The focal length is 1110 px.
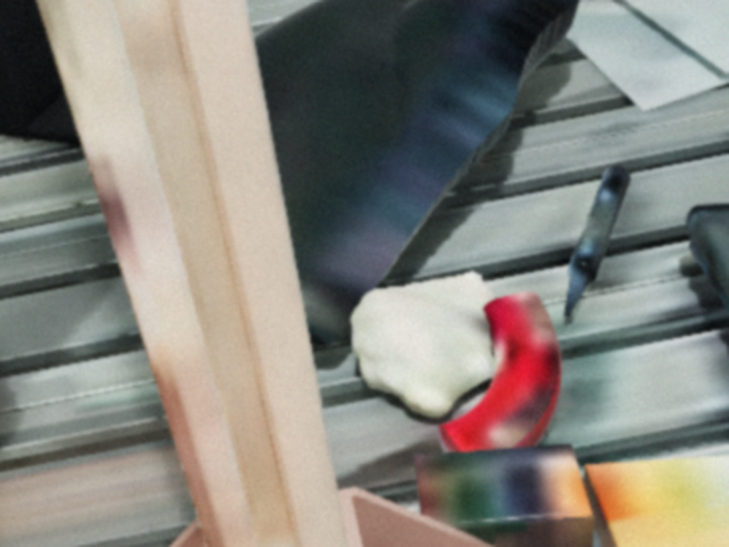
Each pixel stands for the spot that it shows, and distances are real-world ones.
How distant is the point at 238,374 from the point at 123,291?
0.21 metres

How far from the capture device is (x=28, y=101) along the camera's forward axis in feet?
1.64

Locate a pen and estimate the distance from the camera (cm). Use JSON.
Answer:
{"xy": [593, 234], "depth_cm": 39.5}

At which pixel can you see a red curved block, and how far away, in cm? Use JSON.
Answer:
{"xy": [524, 390], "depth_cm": 33.6}

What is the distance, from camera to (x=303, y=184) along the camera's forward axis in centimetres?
37.8

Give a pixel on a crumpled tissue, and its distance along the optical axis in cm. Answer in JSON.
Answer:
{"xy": [413, 358], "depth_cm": 34.6}

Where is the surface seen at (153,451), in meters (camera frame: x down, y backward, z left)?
(0.057, -0.351, 0.068)

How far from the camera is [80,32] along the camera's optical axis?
0.16 metres

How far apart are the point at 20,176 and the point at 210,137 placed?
0.34 m

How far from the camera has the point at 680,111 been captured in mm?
467

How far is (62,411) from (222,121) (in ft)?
0.73

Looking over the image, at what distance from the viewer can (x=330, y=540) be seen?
241 millimetres

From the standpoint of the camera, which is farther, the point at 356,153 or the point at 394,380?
the point at 356,153

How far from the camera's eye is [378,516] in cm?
28.0

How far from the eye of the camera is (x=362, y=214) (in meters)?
0.38

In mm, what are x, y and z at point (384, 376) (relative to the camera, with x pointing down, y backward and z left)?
(32, -348, -6)

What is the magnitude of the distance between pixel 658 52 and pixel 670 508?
0.868 ft

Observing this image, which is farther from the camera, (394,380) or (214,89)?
(394,380)

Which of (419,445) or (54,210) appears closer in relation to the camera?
(419,445)

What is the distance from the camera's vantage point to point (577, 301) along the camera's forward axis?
1.236 ft
